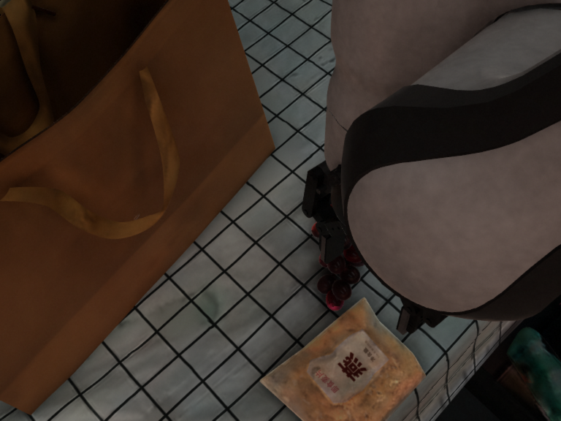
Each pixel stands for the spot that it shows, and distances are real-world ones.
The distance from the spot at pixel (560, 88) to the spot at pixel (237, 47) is 49.6 cm.
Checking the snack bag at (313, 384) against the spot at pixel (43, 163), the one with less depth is the spot at pixel (43, 163).
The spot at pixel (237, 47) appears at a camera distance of 62.8 cm.
